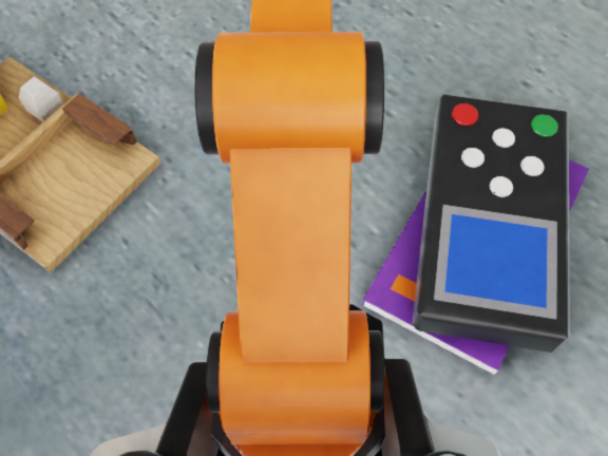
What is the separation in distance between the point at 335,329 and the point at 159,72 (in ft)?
0.872

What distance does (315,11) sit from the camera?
116 millimetres

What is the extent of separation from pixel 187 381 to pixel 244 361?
2.6 centimetres

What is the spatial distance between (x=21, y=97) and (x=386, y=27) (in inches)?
7.53

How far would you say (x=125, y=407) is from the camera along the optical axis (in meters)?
0.273

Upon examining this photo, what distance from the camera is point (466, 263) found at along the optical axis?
0.272 m

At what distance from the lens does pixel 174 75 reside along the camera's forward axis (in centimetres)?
35.4

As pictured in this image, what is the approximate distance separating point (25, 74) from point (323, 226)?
28.4cm

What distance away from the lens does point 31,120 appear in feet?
1.090

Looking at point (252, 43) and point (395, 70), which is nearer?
point (252, 43)

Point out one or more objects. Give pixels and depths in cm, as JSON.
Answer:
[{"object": "controller", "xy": [478, 145], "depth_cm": 29.9}]

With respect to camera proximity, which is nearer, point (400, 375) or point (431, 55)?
point (400, 375)

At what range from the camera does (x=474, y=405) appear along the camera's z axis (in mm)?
272

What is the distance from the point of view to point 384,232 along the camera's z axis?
0.309 m

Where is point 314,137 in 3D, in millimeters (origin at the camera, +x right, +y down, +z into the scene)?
(2, -14, 108)

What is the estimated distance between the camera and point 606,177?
32.1 centimetres

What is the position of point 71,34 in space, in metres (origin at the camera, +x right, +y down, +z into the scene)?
(-0.126, -0.105, 0.368)

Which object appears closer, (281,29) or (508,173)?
(281,29)
